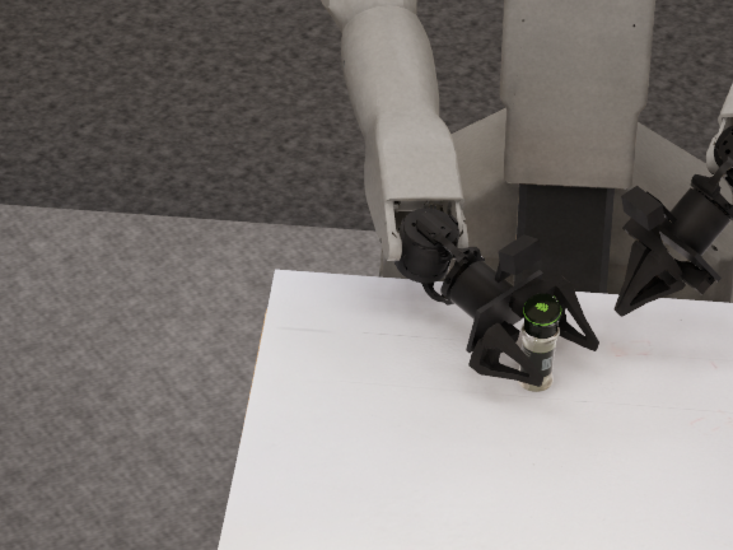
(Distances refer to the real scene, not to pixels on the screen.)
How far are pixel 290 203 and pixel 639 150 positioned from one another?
2.648ft

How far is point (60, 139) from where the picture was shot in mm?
5087

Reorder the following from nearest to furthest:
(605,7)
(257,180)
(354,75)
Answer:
(354,75) → (605,7) → (257,180)

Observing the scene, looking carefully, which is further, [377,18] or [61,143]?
[61,143]

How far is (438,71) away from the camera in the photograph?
207.11 inches

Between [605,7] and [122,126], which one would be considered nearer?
[605,7]

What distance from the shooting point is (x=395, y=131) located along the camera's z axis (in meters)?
3.515

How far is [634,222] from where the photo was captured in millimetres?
3384

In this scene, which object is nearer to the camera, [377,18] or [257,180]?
[377,18]

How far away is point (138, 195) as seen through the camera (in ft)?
16.298

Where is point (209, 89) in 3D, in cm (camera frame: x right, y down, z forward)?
(-26.2, -30.9, 520.8)

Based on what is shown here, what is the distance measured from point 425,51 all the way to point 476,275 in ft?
1.051

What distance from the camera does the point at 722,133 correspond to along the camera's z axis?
11.099 ft

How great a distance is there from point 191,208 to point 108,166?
177 mm

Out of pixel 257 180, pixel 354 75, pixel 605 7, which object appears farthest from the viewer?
pixel 257 180

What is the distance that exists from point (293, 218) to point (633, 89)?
113.3cm

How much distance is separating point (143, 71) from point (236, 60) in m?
0.159

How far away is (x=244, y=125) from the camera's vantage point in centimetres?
512.7

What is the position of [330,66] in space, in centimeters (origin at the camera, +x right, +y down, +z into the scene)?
(-6.1, -35.1, 526.8)

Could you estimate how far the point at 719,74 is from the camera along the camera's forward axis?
5.267m

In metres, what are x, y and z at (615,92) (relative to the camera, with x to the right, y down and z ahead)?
(0.311, -0.228, 3.898)

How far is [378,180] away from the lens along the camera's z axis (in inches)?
137.71

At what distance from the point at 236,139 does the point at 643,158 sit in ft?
3.220
